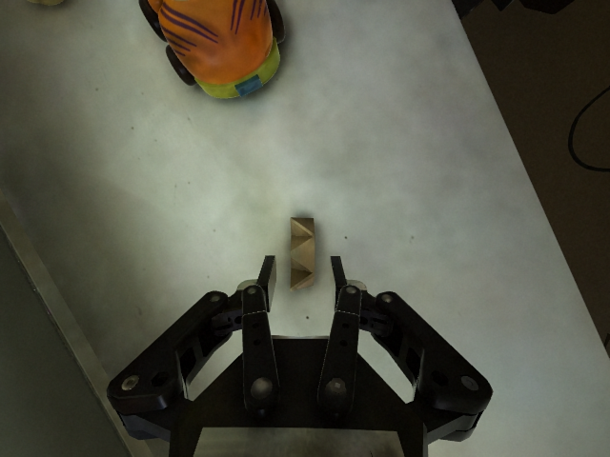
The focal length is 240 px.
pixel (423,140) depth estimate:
22.2 centimeters
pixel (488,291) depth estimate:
23.0 centimeters
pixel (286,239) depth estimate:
22.5 centimeters
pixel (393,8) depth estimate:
21.5 centimeters
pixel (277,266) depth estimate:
22.6 centimeters
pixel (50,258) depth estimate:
22.3 centimeters
